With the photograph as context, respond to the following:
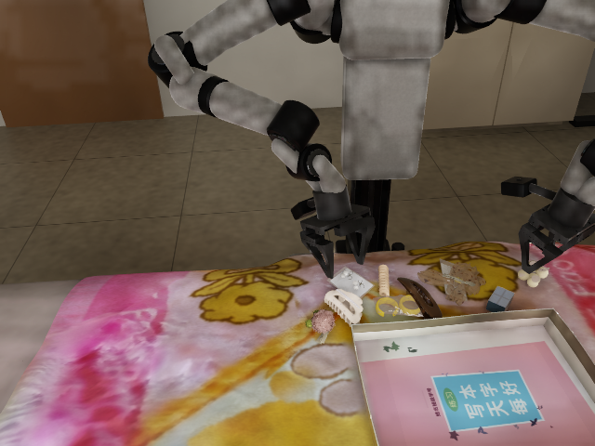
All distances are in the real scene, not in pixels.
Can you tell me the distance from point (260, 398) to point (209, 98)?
46.5cm

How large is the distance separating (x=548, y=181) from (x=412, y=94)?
1.593m

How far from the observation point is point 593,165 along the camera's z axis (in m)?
0.747

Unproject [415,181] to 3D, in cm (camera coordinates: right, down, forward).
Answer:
(54.2, -19.1, 238.9)

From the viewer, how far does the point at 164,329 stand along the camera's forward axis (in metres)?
0.828

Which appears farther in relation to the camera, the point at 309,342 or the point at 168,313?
the point at 168,313

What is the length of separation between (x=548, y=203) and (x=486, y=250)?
4.723ft

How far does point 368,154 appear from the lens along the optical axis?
1.129m

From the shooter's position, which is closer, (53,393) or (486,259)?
(53,393)

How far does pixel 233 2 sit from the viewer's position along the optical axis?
2.880ft

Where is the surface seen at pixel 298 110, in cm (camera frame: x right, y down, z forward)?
(0.2, -16.5, 75.7)

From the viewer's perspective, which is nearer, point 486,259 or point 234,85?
point 234,85

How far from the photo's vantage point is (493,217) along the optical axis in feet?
6.987

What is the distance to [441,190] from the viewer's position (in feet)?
7.596

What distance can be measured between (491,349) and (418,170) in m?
1.782

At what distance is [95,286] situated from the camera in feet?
3.052

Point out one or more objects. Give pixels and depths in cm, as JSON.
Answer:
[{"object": "brown oval hair clip", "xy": [431, 313], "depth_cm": 80.0}, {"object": "small blue box", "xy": [498, 298], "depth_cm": 82.6}, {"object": "pink fluffy hair clip", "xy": [323, 325], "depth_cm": 80.0}, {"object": "beige coil hair tie", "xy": [383, 273], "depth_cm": 88.4}]

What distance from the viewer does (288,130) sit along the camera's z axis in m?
0.750
